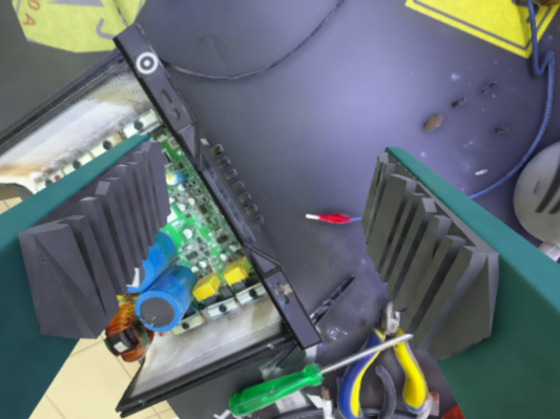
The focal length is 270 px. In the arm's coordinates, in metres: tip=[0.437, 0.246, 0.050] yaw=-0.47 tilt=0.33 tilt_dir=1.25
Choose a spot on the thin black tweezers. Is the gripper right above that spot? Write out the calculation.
Thin black tweezers: at (325, 306)
Spot straight below the gripper: (276, 159)
Gap right in the picture ~ 0.052 m
Gap up in the picture ~ -0.126 m
Picture right, in the arm's axes = (cos(yaw), sin(yaw)) = (cos(-0.47), sin(-0.47)) = (0.892, -0.453)
Picture up, in the arm's axes = (-sin(yaw), cos(yaw)) = (0.453, 0.892)
Move = gap right * picture right + gap up * picture up = 0.052 * (0.892, -0.453) + (-0.126) * (0.453, 0.892) = (-0.011, -0.136) m
New position = tip + move = (0.437, 0.246) + (-0.011, -0.136) = (0.426, 0.110) m
Length of the move = sqrt((-0.011)**2 + (-0.136)**2) = 0.136 m
Lined up (within 0.02 m)? 0.136 >= 0.02, so no
